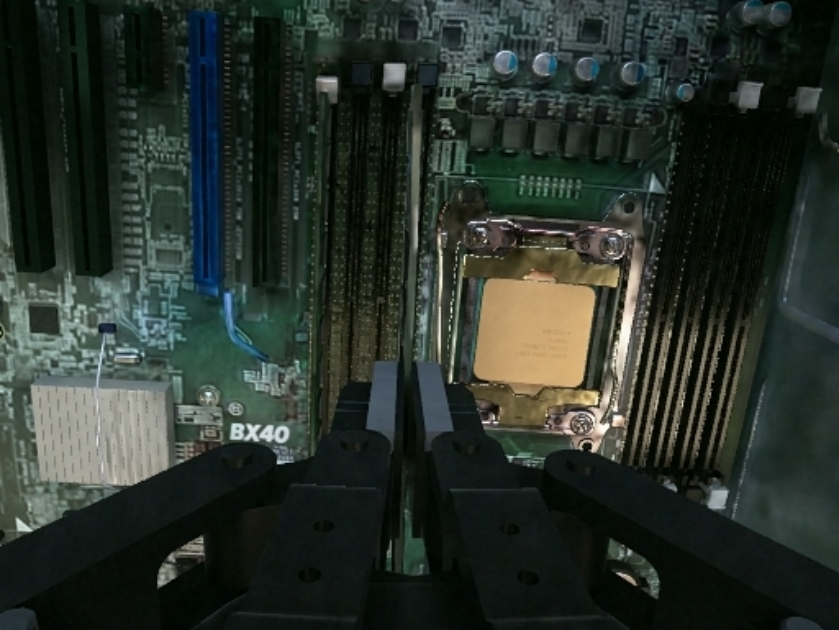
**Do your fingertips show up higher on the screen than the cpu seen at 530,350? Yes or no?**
No.

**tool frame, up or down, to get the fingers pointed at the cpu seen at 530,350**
Down.

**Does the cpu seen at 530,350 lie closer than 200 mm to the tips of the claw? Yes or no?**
Yes.

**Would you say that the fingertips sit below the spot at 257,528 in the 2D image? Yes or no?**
No.

